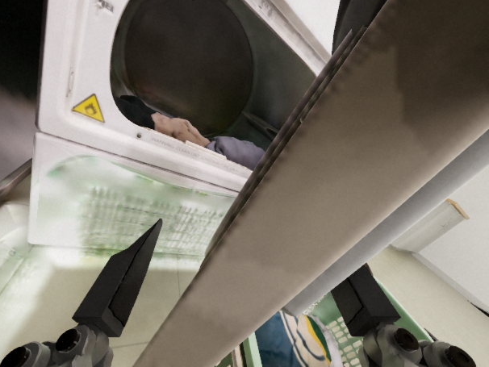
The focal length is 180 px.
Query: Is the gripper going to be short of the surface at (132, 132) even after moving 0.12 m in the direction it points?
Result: Yes.
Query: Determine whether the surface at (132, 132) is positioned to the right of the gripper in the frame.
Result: No.
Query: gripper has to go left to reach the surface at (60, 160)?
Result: Yes.
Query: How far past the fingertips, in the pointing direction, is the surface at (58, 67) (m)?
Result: Approx. 0.251 m.
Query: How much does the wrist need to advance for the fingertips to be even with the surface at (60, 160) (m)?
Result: Approx. 0.236 m.
